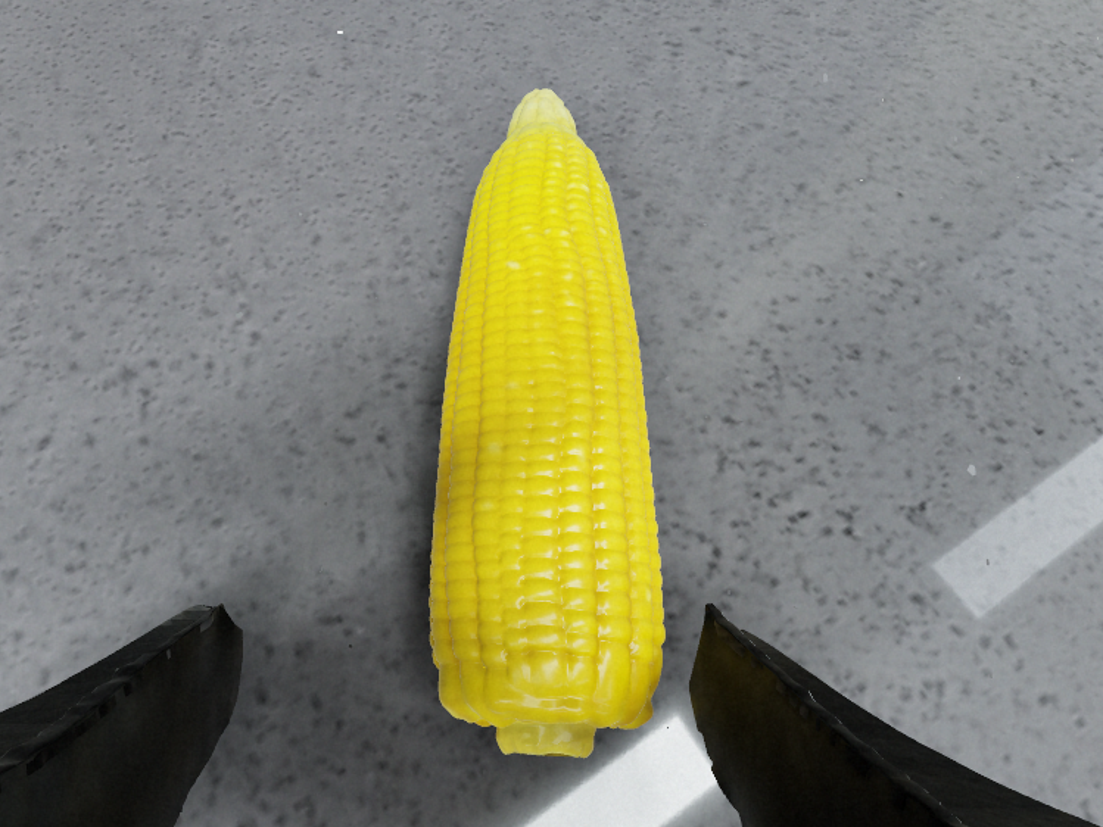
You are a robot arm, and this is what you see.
Ignore everything else; how wide is the yellow corn?
[a] 1.8 centimeters
[b] 2.8 centimeters
[c] 6.6 centimeters
[d] 4.3 centimeters

d

Depth to the yellow corn, please.
[a] 14.1 centimeters
[b] 8.3 centimeters

a

